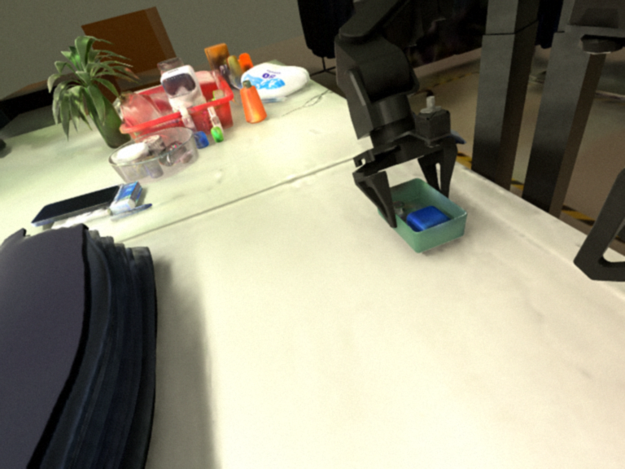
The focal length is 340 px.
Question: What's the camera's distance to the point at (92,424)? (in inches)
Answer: About 10.0 inches.

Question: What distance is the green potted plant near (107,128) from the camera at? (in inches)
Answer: About 38.1 inches.

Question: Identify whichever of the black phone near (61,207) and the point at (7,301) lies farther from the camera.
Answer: The black phone near (61,207).

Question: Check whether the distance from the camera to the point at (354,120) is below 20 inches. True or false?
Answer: True.

